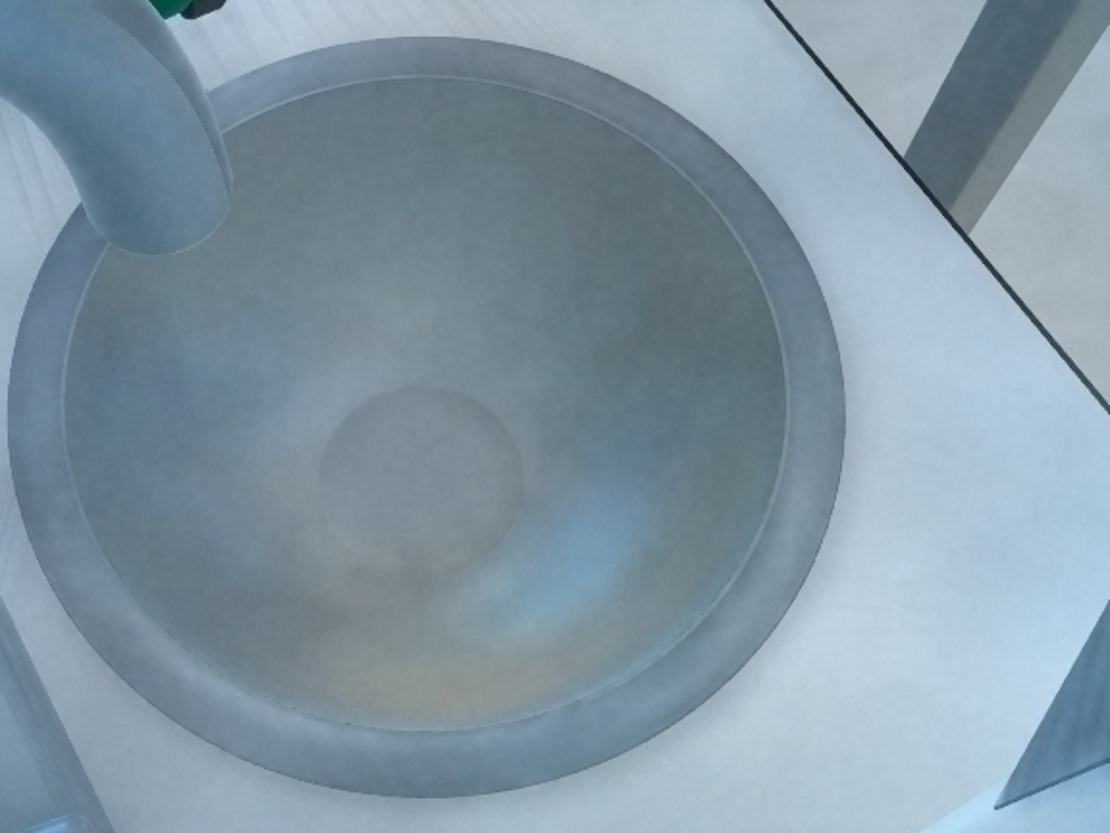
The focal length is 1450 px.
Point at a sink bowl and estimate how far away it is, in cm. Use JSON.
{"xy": [440, 348], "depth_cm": 34.7}
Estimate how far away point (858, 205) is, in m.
0.295
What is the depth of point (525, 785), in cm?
24.9
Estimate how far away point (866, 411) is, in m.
0.276
